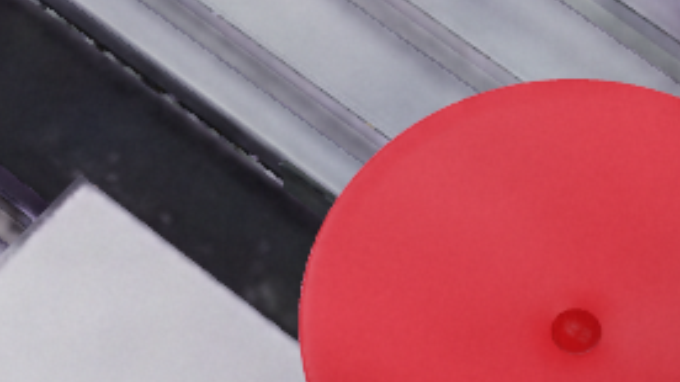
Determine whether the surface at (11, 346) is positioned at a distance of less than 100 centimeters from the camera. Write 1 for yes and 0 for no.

1

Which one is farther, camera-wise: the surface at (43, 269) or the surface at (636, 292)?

the surface at (43, 269)

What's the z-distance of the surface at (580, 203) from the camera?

55.0 centimeters

